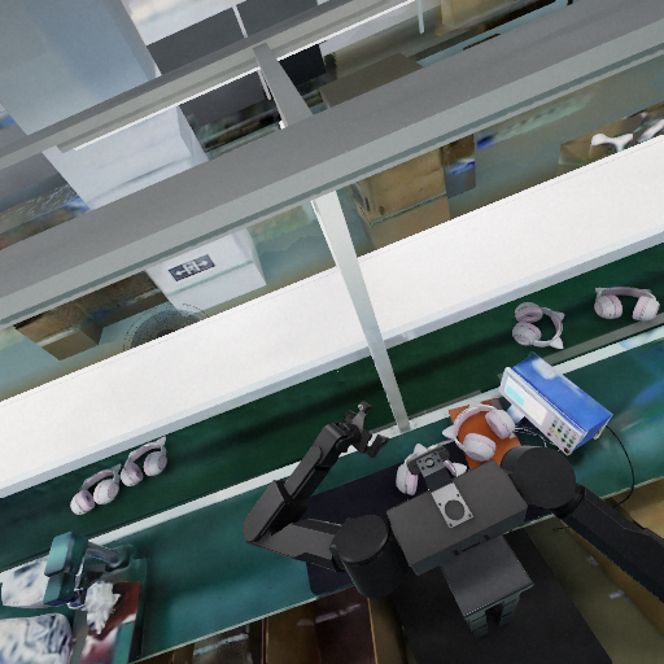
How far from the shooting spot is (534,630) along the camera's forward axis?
136.5cm

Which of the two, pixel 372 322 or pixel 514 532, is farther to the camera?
pixel 514 532

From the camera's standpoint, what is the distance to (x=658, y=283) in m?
1.53

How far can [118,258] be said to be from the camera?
446mm

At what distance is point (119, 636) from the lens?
48.73 inches

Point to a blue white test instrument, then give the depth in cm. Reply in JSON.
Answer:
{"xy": [540, 403], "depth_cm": 119.7}

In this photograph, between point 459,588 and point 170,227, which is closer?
point 170,227

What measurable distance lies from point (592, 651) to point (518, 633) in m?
0.23

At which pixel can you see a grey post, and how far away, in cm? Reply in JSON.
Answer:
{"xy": [362, 310], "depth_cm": 95.5}

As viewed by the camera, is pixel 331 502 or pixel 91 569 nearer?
pixel 331 502

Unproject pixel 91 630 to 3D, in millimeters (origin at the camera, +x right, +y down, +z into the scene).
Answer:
(-799, 993, 1274)

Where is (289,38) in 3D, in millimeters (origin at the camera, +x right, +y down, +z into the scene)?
(-108, -754, 985)

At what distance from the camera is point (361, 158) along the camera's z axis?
43.0 centimetres

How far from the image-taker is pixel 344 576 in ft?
3.92

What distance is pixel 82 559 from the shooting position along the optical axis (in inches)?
48.55

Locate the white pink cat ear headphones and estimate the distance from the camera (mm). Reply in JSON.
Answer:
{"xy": [472, 442], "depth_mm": 1249}

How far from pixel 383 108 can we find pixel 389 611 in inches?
67.98

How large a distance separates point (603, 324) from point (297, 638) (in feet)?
5.52

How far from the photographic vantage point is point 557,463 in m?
0.80

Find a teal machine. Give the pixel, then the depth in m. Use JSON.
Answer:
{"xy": [62, 562], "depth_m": 1.170}

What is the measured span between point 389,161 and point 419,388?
1192mm
